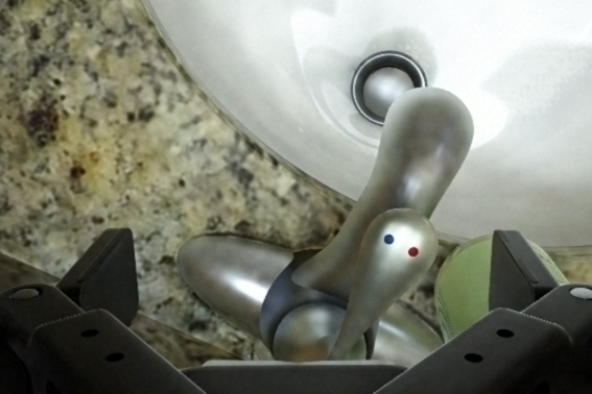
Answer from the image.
Looking at the image, how far left or right of the fingertips is the tap handle?
About 2.2 cm to the right.
My camera shows the tap handle; should I move up or down in this frame to point straight at it?
Down from the camera's view.
Do I correct left or right to get aligned with the tap at (x=420, y=139)?
I'd say right.
